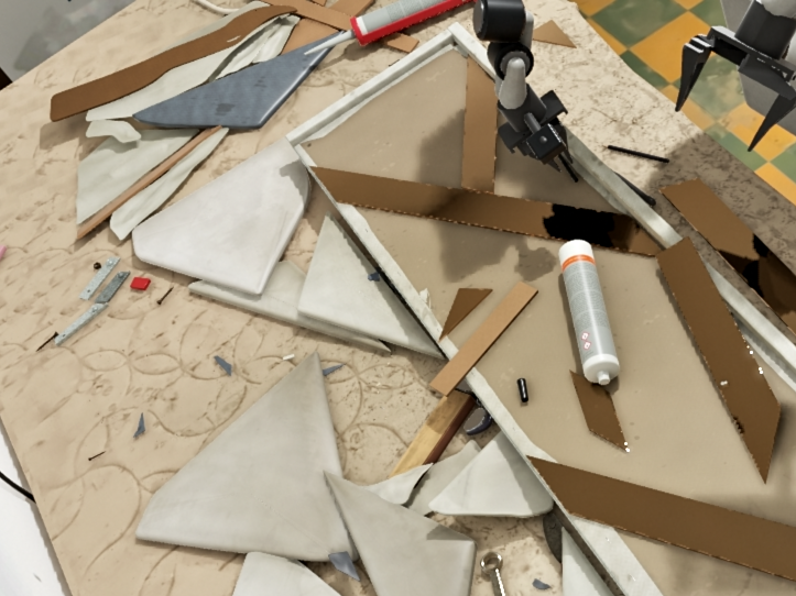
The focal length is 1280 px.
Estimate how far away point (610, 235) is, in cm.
185.1
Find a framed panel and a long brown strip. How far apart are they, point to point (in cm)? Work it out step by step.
Framed panel: pixel (662, 385), depth ≈ 168.0 cm
Long brown strip: pixel (639, 509), depth ≈ 157.6 cm
Gap in the image plane ≈ 15.2 cm
Depth gap = 168.0 - 157.6 = 10.4 cm
Straight-line distance = sqrt(gap in the image plane^2 + depth gap^2) = sqrt(15.2^2 + 10.4^2) = 18.4 cm
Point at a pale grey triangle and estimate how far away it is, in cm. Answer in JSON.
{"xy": [239, 471], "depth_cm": 186.0}
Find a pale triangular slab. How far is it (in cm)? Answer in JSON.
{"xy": [349, 305], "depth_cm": 197.7}
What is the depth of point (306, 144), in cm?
219.0
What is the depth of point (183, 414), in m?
1.996
